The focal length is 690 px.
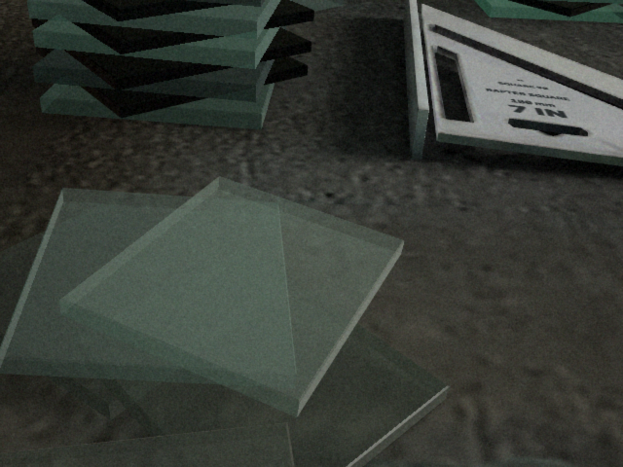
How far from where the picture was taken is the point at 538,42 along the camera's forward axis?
1.332 ft

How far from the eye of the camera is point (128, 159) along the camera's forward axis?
25.6cm

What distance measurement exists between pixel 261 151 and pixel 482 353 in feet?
0.415

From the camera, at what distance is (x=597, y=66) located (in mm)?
375

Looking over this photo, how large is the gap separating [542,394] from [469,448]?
0.089 feet

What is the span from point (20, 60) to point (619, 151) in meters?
0.273

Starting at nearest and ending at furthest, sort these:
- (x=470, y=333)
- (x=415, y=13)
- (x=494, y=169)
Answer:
(x=470, y=333) → (x=494, y=169) → (x=415, y=13)

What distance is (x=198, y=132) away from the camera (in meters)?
0.278

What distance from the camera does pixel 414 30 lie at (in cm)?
34.0

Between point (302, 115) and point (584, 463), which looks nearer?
point (584, 463)

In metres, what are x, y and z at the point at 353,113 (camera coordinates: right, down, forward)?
(0.019, -0.053, 0.303)

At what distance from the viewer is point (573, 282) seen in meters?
0.206

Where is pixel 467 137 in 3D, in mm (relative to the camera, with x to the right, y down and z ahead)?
(59, -36, 261)

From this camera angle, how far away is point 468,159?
27.2 cm

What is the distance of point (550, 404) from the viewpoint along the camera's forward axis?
0.165m
